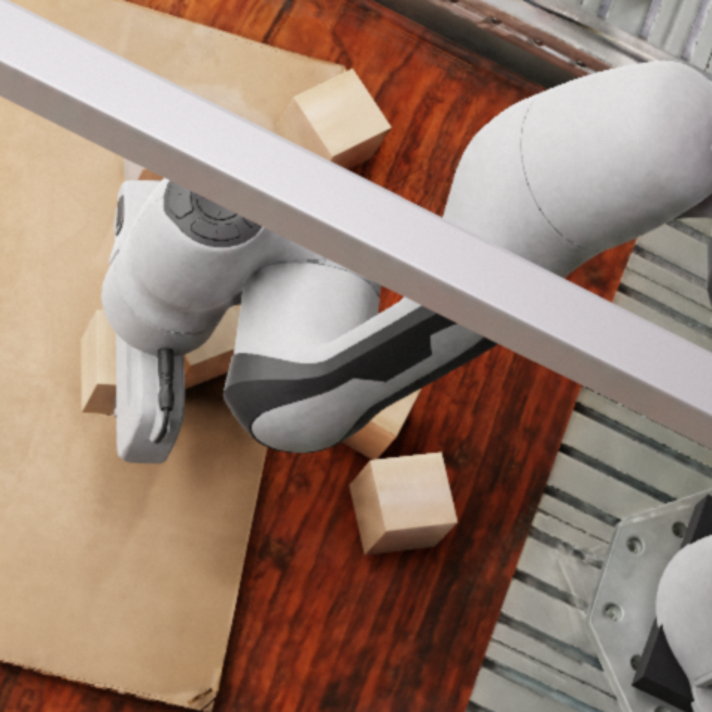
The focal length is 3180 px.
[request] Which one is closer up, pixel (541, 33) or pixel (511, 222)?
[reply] pixel (511, 222)
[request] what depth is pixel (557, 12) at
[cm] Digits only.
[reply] 267
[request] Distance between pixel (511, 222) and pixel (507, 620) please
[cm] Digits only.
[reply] 59
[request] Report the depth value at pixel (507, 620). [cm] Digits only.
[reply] 254
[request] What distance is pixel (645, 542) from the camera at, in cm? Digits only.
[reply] 257
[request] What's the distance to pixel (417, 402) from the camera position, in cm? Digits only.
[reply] 257
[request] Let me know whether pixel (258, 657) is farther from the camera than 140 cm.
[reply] Yes
